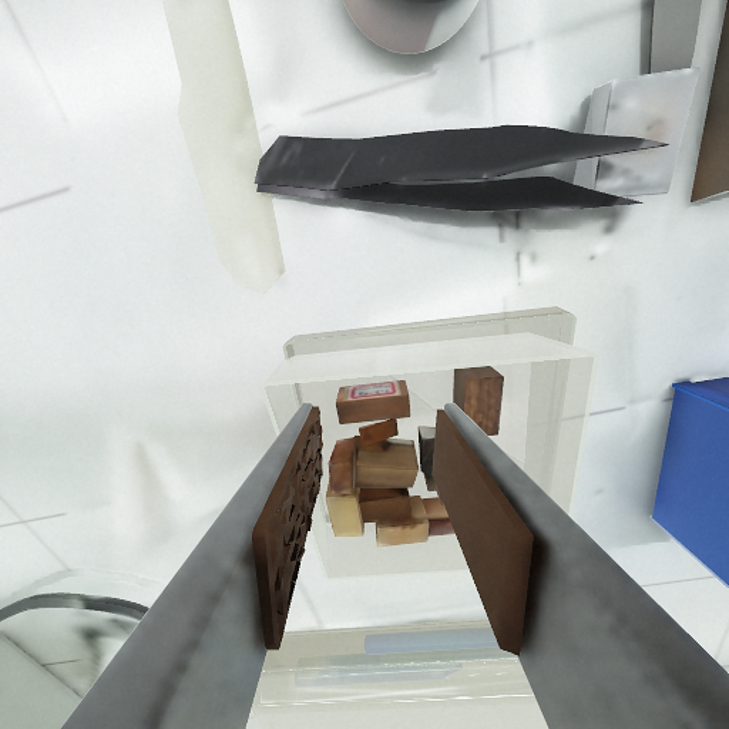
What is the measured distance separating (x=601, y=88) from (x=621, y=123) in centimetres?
1.4

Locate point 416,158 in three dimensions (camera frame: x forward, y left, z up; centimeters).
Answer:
(9.3, -1.9, 7.4)

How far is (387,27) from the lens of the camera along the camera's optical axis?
82 mm

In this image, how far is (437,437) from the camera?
0.270ft

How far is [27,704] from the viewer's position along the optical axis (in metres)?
0.218

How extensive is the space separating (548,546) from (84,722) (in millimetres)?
51

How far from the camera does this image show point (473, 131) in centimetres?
8.9

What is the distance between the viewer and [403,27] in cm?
8.0

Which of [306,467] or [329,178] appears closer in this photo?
[306,467]

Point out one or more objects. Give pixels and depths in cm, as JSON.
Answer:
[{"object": "wooden block", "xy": [412, 534], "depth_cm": 14.1}, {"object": "clear rectangular tray", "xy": [348, 339], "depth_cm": 12.4}, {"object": "black tweezers", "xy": [306, 175], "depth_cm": 9.9}, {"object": "small whitish block", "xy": [651, 117], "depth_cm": 8.3}]

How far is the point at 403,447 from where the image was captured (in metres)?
0.135

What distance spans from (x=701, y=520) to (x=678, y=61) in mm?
199

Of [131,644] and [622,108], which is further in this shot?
[622,108]

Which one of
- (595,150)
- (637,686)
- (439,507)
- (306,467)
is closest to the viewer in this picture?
(637,686)

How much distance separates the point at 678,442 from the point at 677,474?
2.0 cm

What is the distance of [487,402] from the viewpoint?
0.371 feet

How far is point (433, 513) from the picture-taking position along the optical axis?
0.474 ft

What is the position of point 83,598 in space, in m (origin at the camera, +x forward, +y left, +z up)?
(0.165, 0.179, -0.149)
